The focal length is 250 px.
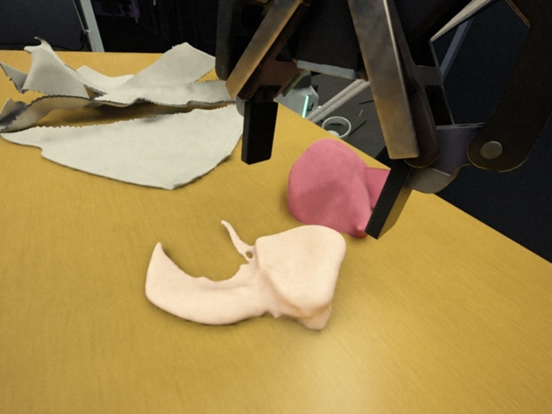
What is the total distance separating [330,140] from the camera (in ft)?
1.201

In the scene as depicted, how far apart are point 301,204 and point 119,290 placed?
204mm

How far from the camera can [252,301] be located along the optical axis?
21.2 cm

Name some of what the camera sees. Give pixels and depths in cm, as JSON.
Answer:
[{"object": "jagged off-white sheet", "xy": [160, 153], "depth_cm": 40.1}]

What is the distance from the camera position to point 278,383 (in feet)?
0.593

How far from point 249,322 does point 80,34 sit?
1742 millimetres

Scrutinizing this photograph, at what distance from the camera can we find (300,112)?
811 millimetres

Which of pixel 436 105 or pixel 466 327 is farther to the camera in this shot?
pixel 466 327

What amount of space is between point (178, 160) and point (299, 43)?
1.052 ft

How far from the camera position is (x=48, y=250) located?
24.4cm

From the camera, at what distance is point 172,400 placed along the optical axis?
0.167m

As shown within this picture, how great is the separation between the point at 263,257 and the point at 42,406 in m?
0.173

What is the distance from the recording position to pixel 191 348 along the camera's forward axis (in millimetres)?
192

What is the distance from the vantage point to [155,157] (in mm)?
389

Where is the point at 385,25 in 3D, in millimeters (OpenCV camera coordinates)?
(34, -56, 79)

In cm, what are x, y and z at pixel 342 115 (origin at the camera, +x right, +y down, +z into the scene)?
(26.1, -36.2, 101.0)

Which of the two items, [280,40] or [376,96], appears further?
[280,40]

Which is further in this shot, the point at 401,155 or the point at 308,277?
the point at 308,277
